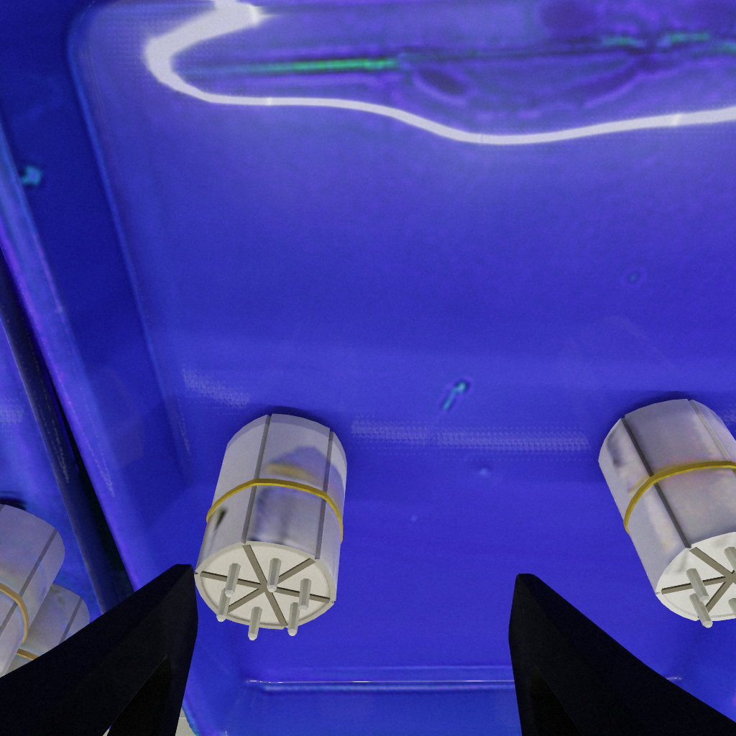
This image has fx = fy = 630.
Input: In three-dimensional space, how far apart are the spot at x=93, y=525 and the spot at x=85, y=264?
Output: approximately 9.4 centimeters
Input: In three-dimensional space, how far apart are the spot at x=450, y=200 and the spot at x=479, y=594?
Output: approximately 17.1 centimeters
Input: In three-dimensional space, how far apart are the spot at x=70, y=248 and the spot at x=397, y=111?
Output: approximately 9.0 centimeters
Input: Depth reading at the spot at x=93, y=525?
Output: approximately 21.4 centimeters
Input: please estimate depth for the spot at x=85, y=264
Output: approximately 16.9 centimeters
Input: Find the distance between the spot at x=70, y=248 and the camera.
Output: approximately 16.3 centimeters
